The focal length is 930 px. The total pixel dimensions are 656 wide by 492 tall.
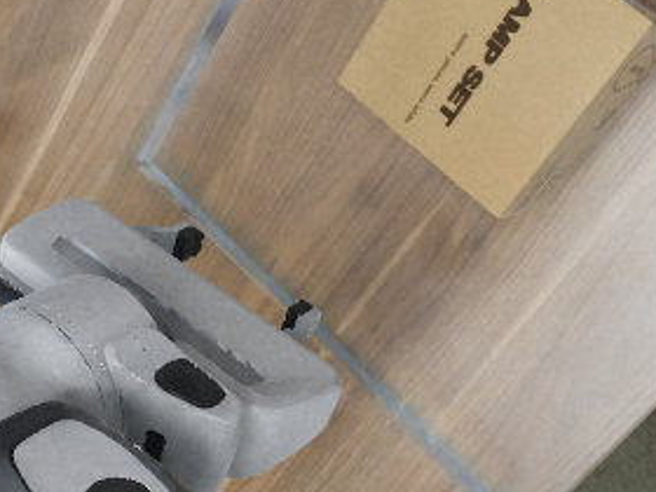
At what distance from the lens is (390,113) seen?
63.0cm

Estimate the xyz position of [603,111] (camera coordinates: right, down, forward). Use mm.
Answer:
(178, -87, 599)

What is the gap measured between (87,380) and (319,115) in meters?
0.394

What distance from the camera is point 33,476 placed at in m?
0.341

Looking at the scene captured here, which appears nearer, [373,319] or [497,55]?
[497,55]

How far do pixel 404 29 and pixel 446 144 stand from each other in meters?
0.081

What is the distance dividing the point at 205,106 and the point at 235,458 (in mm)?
420

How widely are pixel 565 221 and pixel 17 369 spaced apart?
0.418 m

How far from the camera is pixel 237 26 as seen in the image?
0.777 m

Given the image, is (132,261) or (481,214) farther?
(481,214)

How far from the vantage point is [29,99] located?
0.900 meters

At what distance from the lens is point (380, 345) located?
0.762 metres

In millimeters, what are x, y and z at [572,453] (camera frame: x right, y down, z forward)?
(185, 156, 699)

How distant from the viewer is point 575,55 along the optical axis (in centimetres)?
56.5

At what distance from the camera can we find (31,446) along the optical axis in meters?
0.352

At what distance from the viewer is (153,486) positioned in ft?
1.181
